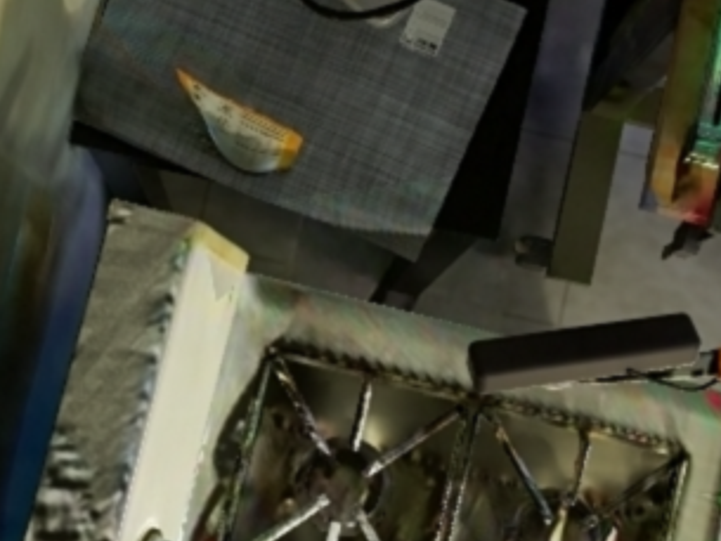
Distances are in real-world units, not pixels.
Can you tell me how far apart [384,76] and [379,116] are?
0.156 feet

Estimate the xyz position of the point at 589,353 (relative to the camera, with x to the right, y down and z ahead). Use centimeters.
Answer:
(16.8, 6.0, 104.9)

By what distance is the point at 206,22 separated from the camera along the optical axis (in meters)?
1.62

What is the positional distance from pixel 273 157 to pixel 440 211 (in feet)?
0.70

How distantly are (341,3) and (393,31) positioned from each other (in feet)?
0.23

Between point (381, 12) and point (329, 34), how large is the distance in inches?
11.38

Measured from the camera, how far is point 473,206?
1618 millimetres

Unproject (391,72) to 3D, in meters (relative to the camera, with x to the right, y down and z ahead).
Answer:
(0.035, -0.229, 1.629)

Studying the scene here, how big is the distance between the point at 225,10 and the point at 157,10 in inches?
3.11

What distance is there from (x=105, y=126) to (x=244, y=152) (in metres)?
0.18

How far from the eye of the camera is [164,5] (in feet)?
5.32

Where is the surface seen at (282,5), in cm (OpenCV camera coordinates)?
(-9.1, -30.7, 163.0)

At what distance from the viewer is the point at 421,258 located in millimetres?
1940

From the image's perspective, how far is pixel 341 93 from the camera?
162.2 centimetres

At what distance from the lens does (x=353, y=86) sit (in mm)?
1624

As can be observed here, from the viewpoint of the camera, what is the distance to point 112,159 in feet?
5.52

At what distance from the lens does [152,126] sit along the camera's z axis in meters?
1.60

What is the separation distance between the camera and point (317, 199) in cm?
160.6
